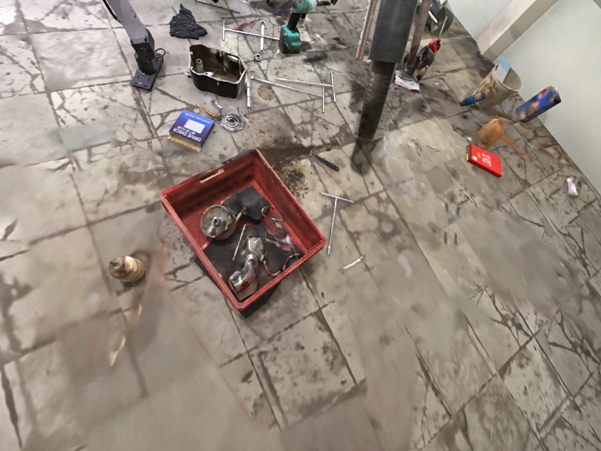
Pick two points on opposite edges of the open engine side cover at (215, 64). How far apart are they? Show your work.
Physical span ≈ 18.8 cm
Edge pixels: (209, 92), (220, 48)
Span in pixels = √((220 − 209)² + (92 − 48)²) = 45 px
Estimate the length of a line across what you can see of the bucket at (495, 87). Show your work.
Physical span ≈ 17.8 cm
Edge pixels: (485, 77), (506, 98)
Span in pixels = √((506 − 485)² + (98 − 77)²) = 30 px
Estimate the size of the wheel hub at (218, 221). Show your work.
Physical span ≈ 12.2 cm
Edge pixels: (202, 216), (234, 227)
Span in pixels = √((234 − 202)² + (227 − 216)²) = 34 px
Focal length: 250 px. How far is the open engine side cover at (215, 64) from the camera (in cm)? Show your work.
Distance = focal length × physical span ÷ span in pixels = 250 × 18.8 ÷ 45 = 104.4 cm
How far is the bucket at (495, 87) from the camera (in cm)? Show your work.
Distance = focal length × physical span ÷ span in pixels = 250 × 17.8 ÷ 30 = 148.3 cm
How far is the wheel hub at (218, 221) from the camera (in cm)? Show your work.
Distance = focal length × physical span ÷ span in pixels = 250 × 12.2 ÷ 34 = 89.7 cm
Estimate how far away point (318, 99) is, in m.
1.249
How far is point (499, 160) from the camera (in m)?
1.429
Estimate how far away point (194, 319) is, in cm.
81.1
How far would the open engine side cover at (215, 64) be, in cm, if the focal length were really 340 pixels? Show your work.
Distance = focal length × physical span ÷ span in pixels = 340 × 18.8 ÷ 45 = 142.0 cm
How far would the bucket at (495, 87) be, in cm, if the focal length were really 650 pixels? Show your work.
Distance = focal length × physical span ÷ span in pixels = 650 × 17.8 ÷ 30 = 385.7 cm
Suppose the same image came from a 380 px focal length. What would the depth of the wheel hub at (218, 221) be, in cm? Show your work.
Distance = focal length × physical span ÷ span in pixels = 380 × 12.2 ÷ 34 = 136.4 cm
